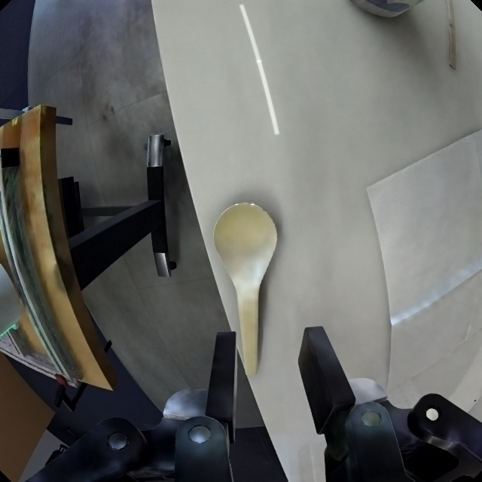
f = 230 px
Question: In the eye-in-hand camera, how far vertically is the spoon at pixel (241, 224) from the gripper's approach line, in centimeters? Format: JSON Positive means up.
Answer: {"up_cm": 3.7}

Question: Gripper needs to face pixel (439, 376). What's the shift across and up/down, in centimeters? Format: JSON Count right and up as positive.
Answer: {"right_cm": 26.9, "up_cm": -17.6}

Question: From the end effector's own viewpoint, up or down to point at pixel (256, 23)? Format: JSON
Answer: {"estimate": "up"}

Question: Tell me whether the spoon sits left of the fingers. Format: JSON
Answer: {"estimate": true}

